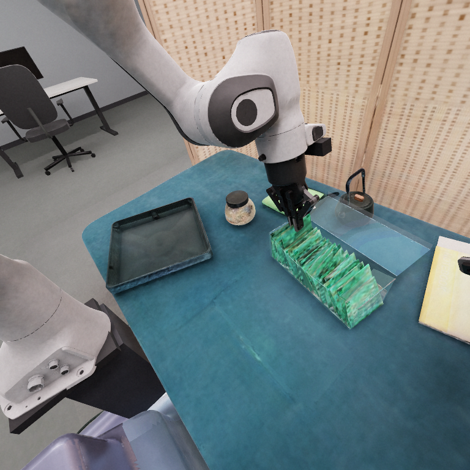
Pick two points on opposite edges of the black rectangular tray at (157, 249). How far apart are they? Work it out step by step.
Real size ≈ 28.0 cm
Edge pixels: (108, 260), (203, 226)
Apparent size = √((203 − 108)² + (260 − 226)²) = 101 px
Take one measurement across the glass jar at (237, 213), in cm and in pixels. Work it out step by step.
Real size ≈ 8.9 cm
Edge pixels: (225, 216), (255, 209)
Apparent size = √((255 − 225)² + (216 − 209)²) = 31 px
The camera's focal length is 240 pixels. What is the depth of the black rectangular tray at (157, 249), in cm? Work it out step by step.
Depth = focal length × real size ÷ apparent size = 240 × 28.0 ÷ 101 = 66.5 cm
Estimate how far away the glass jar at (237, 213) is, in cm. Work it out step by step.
Depth = focal length × real size ÷ apparent size = 240 × 8.9 ÷ 31 = 68.9 cm
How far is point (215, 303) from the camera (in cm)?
55.0
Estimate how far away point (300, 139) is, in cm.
39.6
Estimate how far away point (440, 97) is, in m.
0.711
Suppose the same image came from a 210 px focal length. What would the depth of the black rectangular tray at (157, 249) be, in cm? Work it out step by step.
Depth = focal length × real size ÷ apparent size = 210 × 28.0 ÷ 101 = 58.2 cm
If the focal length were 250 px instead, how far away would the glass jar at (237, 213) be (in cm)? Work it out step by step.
Depth = focal length × real size ÷ apparent size = 250 × 8.9 ÷ 31 = 71.8 cm
